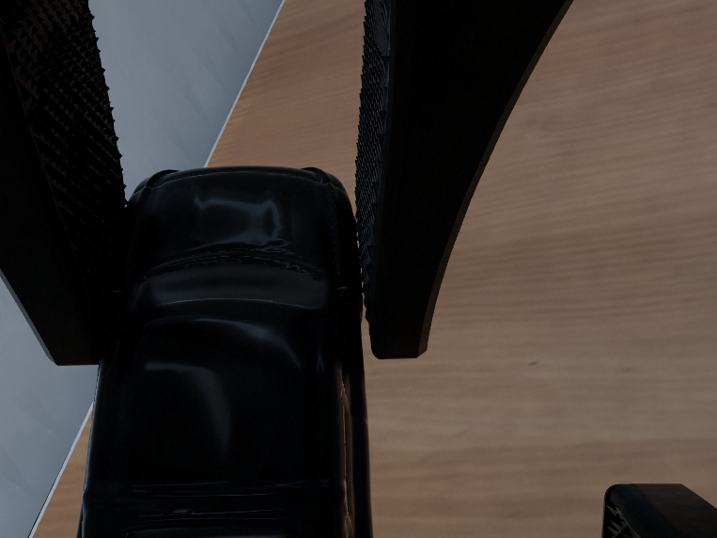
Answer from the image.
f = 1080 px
Q: How much distance separates the camera from the black toy car near (259, 423)?
A: 9.5 cm
Q: Need depth of pixel (682, 238) from the camera.
A: 33.7 cm
Q: what is distance of pixel (455, 439) to the camera
A: 32.5 cm
Q: Pixel (435, 453) or pixel (432, 47): which one is farther away from the camera?
A: pixel (435, 453)
Q: depth from camera for pixel (194, 478)
A: 9.1 cm
Q: Can you tell how far pixel (683, 519) is from the camera?
A: 7.6 cm
Q: Work out how far pixel (683, 519) is from the black toy car near (259, 423).
A: 3.7 cm
Q: Measure pixel (435, 453) to pixel (432, 47), straight line.
A: 25.0 cm
